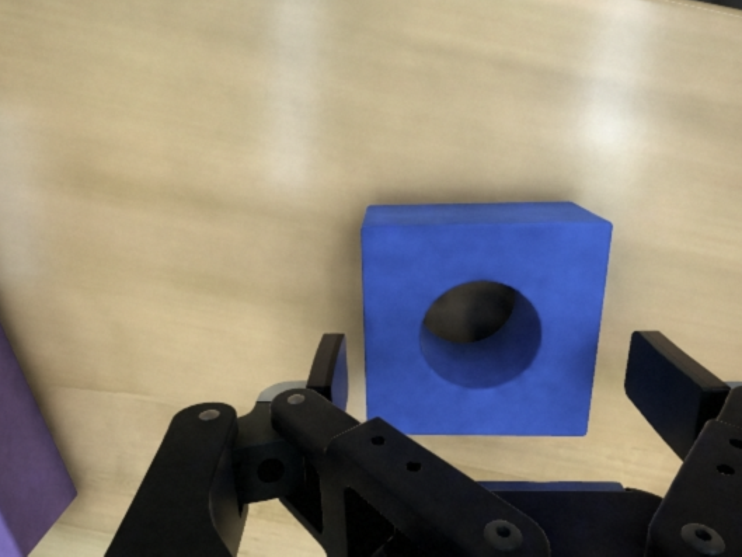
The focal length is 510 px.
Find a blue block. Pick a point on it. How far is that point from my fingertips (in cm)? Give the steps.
Where the fingertips would meet: at (477, 341), depth ≈ 17.0 cm
Blue block: at (537, 372), depth ≈ 16.5 cm
Forward = object depth − fingertip depth = 16.5 − 17.0 = -0.5 cm
Right of the fingertips ≈ 1.9 cm
Down from the fingertips ≈ 1.0 cm
Total distance = √(forward² + right² + down²) = √((-0.5)² + 1.9² + 1.0²) = 2.2 cm
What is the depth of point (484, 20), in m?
0.168
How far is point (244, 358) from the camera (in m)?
0.212
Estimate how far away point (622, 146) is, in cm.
17.8
